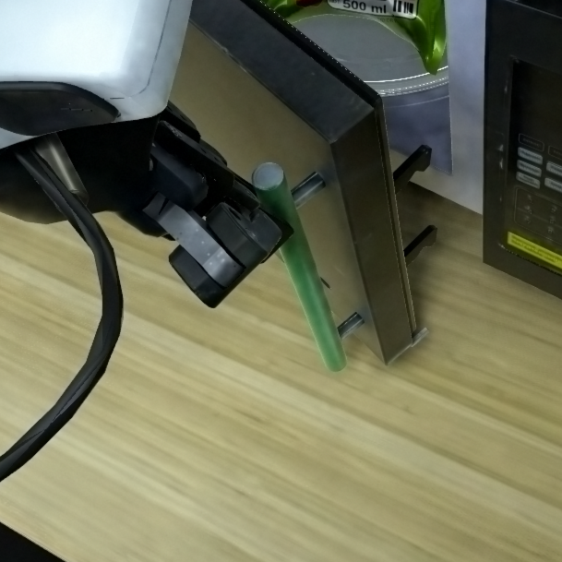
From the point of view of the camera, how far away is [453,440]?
53.4cm

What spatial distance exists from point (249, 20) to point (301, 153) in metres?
0.063

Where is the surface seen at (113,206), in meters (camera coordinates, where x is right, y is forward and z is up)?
(-0.051, 0.264, 0.023)

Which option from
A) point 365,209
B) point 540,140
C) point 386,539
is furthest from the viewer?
point 386,539

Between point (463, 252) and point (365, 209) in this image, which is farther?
point (463, 252)

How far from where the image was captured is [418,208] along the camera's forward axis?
615mm

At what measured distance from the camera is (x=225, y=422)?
0.569 m

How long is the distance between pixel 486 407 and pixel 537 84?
8.83 inches

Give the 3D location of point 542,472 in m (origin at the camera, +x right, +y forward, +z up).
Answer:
(0.156, 0.515, -0.114)

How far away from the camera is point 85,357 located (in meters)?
0.612

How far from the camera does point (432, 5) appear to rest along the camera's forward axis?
1.962 feet

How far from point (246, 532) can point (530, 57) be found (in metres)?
0.324

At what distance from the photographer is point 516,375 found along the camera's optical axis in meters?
0.545

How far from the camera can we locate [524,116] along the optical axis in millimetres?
416

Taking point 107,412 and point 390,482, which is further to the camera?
point 107,412

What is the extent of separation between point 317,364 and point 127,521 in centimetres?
15.8

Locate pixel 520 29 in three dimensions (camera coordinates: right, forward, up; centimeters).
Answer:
(10.2, 36.7, 10.7)

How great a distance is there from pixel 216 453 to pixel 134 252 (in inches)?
6.77

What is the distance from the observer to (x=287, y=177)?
1.435 feet

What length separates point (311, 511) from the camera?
1.741 ft

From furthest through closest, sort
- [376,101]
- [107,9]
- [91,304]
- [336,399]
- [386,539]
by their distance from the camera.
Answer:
[91,304]
[336,399]
[386,539]
[376,101]
[107,9]

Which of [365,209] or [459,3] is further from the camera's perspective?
[459,3]

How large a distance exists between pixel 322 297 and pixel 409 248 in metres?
0.064
